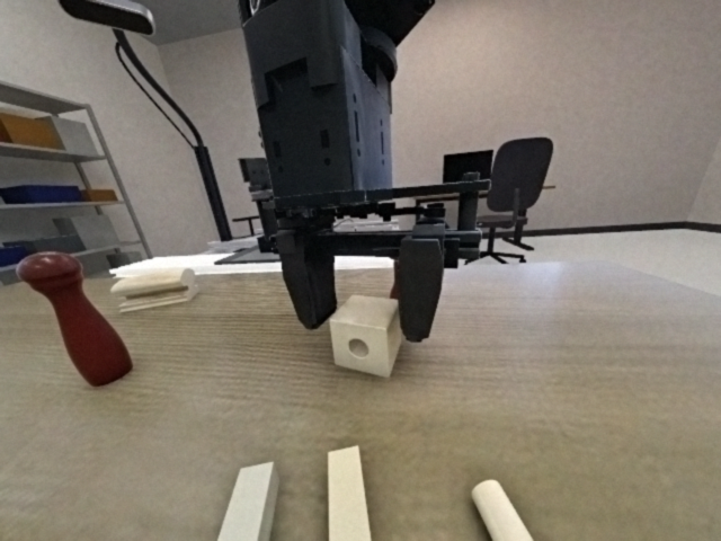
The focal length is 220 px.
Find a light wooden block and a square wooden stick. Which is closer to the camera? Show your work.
Light wooden block: at (144, 291), depth ≈ 20.1 cm
Square wooden stick: at (251, 511), depth ≈ 5.7 cm
Comparison: 5.7 < 20.1
Closer to the camera: square wooden stick
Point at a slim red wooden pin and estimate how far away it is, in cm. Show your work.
Position in the image: (53, 277)
Edges: (38, 252), (118, 379)
Apparent size = sqrt((118 - 38)^2 + (379 - 252)^2) = 150 px
Actual size ≈ 7.2 cm
Depth = focal length * actual size / apparent size = 220 * 7.2 / 150 = 10.6 cm
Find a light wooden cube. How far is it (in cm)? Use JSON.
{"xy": [373, 331], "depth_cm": 9.9}
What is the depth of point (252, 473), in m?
0.064
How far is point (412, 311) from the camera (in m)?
0.088
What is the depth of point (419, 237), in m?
0.077
